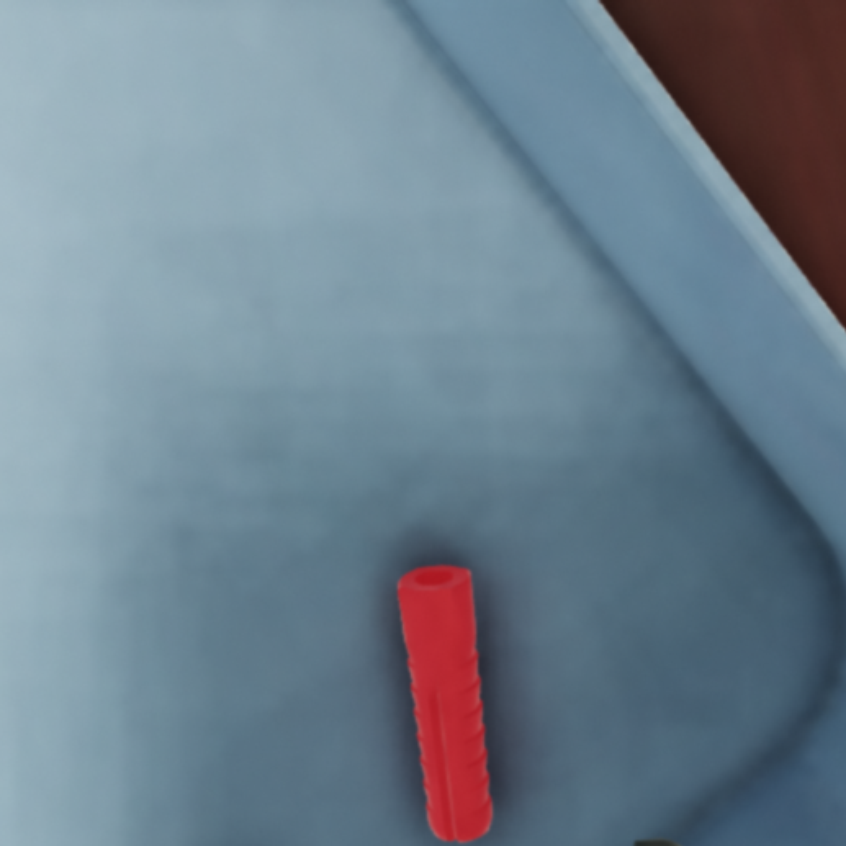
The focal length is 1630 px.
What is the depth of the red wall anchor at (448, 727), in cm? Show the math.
Real span ≈ 2.5 cm
Edges: (432, 566), (460, 842)
Span in pixels = √((460 - 432)² + (842 - 566)²) = 277 px
Distance = focal length × real span / span in pixels = 1630 × 2.5 / 277 = 14.7 cm
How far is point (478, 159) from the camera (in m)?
0.133
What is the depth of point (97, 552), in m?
0.141
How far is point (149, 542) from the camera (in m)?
0.141
